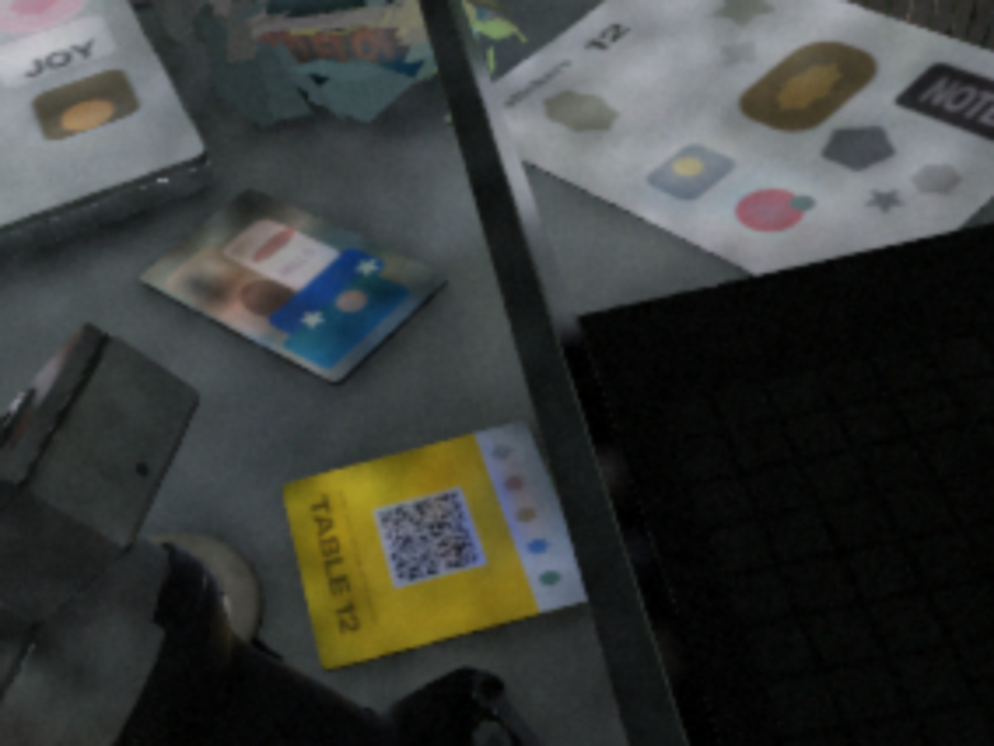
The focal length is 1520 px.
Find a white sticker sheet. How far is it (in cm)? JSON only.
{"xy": [740, 64], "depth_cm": 66.9}
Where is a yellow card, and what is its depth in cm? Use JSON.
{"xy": [404, 537], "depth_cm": 51.4}
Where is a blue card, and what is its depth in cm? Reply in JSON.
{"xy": [348, 313], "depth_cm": 60.0}
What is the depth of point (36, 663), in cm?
30.4
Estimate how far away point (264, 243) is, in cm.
64.2
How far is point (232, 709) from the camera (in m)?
0.327
